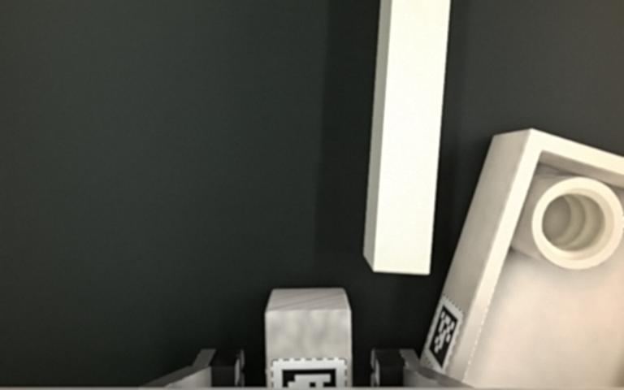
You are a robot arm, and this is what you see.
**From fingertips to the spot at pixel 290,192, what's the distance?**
6.8 cm

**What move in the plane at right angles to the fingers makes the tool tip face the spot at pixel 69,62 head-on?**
9.7 cm left; 11.7 cm up

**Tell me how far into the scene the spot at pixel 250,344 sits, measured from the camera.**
19.3 cm

